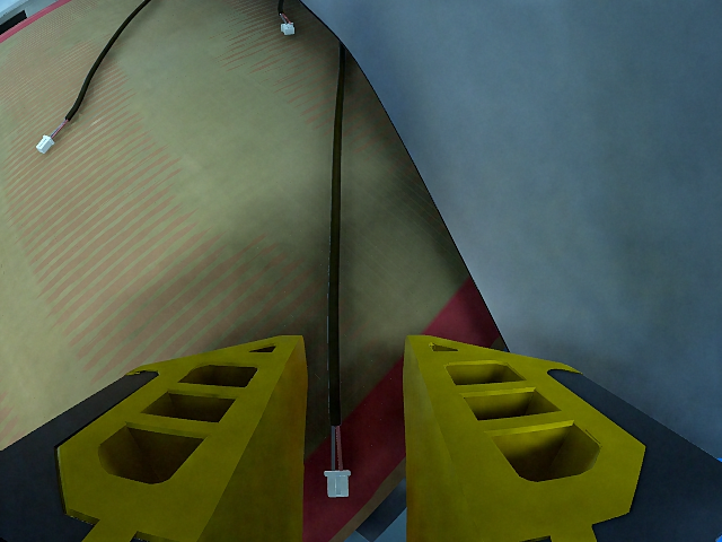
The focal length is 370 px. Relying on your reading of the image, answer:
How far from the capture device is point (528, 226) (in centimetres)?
6.8

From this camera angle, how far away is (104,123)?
0.128 metres

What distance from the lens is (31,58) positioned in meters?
0.144

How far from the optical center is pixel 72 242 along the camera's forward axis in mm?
104

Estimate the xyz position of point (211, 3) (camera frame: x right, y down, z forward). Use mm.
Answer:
(-94, -167, 180)

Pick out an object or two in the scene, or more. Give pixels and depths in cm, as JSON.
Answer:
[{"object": "dark olive-brown cable", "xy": [334, 486], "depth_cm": 8.3}]

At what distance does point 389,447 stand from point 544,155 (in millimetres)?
83

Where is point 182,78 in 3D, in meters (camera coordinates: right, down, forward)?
(-0.084, -0.090, 0.145)

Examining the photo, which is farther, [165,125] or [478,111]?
[165,125]

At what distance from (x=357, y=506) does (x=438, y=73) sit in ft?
0.356

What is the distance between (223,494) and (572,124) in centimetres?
6.2

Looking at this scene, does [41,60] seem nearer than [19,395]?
No

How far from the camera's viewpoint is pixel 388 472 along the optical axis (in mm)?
93

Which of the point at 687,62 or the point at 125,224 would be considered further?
the point at 125,224

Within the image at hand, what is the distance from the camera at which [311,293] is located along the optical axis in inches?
4.41

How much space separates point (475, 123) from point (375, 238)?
0.061 m

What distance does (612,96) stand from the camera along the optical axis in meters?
0.038

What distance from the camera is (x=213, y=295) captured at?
0.349ft
